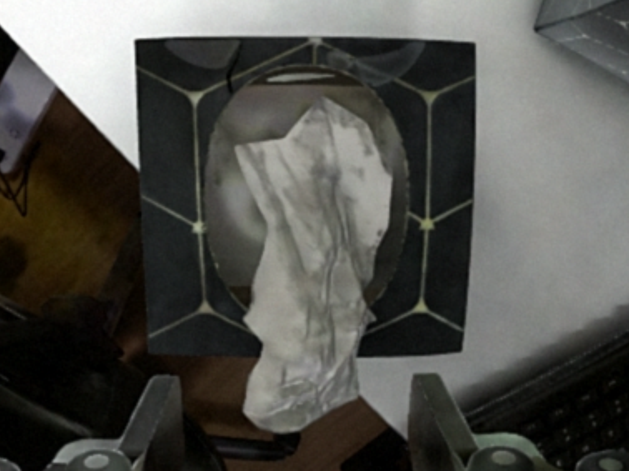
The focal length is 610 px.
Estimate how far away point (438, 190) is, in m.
0.197
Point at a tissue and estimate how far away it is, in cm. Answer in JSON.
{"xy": [300, 376], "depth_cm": 18.6}
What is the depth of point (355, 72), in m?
0.188
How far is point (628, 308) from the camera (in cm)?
34.5
